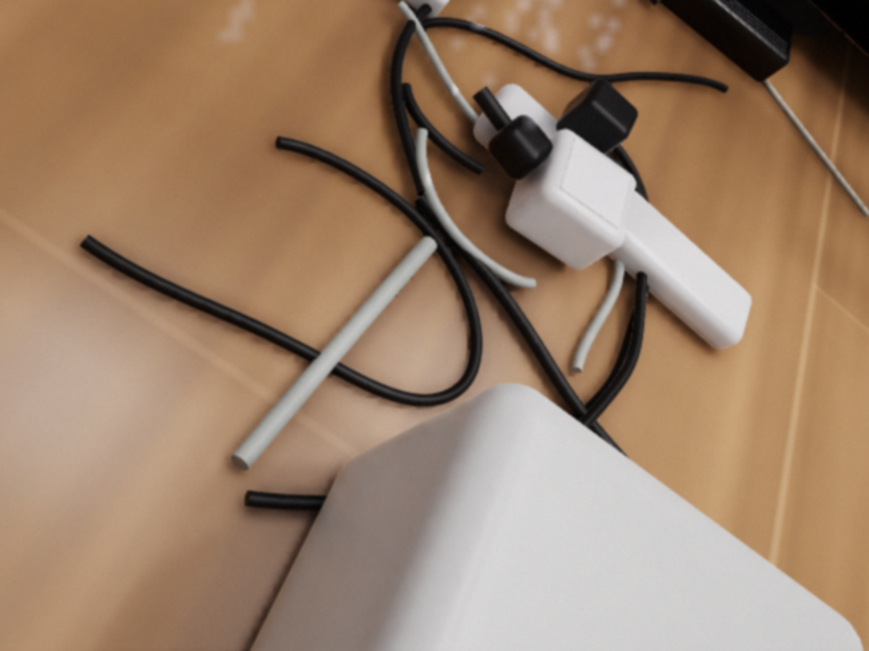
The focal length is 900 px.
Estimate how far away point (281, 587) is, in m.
0.434
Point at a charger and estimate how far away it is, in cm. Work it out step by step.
Pixel: (594, 214)
Opposite edges: (542, 248), (608, 157)
Apparent span = sqrt((608 - 542)**2 + (248 - 157)**2) = 112 px
Real span ~ 7.4 cm
Depth = focal length * real span / apparent span = 900 * 7.4 / 112 = 59.5 cm
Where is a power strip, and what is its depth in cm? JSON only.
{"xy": [670, 253], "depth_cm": 64.0}
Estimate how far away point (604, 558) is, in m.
0.339
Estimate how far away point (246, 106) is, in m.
0.535
